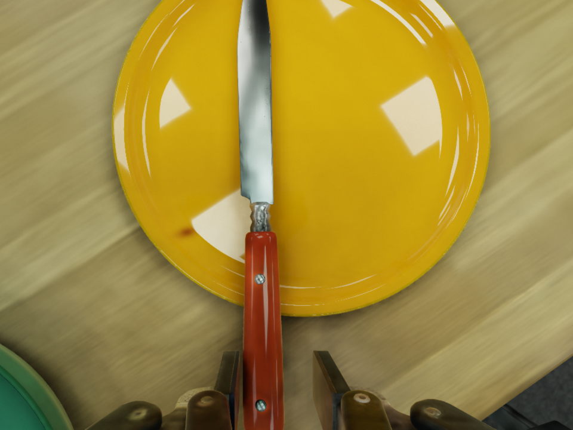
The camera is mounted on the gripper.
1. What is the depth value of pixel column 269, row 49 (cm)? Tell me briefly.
About 14.7 cm from the camera.
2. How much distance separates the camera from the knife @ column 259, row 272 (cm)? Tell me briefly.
13.1 cm from the camera.
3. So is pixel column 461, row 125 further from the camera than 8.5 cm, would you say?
yes
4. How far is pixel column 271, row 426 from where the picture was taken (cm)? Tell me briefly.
The depth is 12.3 cm.
